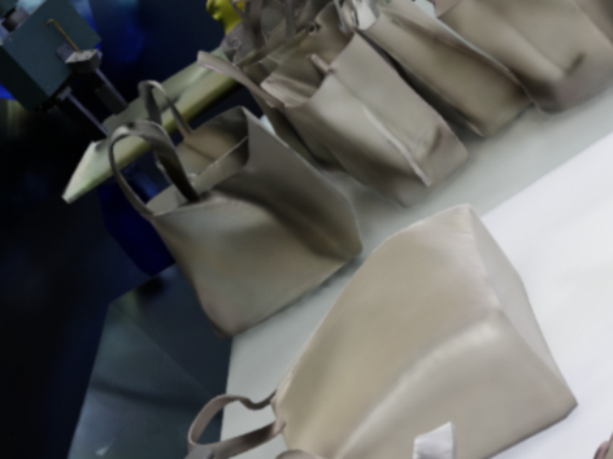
- Which of the beige tote bag located at x=239, y=266 and the spot at pixel x=575, y=215 is at the front, depth-wise?
- The spot at pixel x=575, y=215.
- Give me the range from the camera to the spot at pixel x=590, y=27.
- 134 centimeters.
- Tell me the distance from the viewpoint to the spot at pixel x=387, y=390.
- 92 centimeters.
- Who's closer to the camera, the spot at pixel x=377, y=156 or the spot at pixel x=447, y=272?
- The spot at pixel x=447, y=272.
- The spot at pixel x=303, y=193: less than 230 centimeters from camera? True or false?
- True.
- How far away from the viewer does the spot at pixel x=534, y=23 sit?
- 136 centimeters.
- For the log: distance between the beige tote bag located at x=239, y=266 and the spot at pixel x=575, y=215?
- 52 centimeters.
